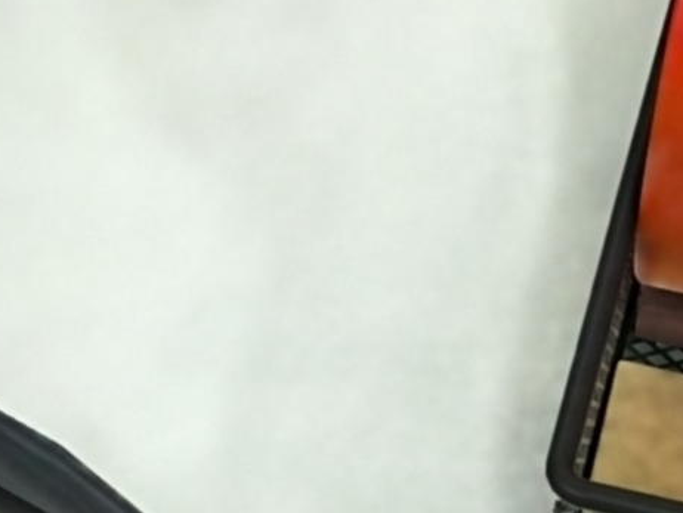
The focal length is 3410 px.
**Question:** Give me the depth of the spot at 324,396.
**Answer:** About 54.8 cm.

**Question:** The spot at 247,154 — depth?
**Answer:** About 57.7 cm.

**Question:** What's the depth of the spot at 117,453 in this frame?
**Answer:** About 54.2 cm.

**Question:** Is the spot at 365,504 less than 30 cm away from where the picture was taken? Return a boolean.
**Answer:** False

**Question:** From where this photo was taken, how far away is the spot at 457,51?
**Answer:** About 59.0 cm.

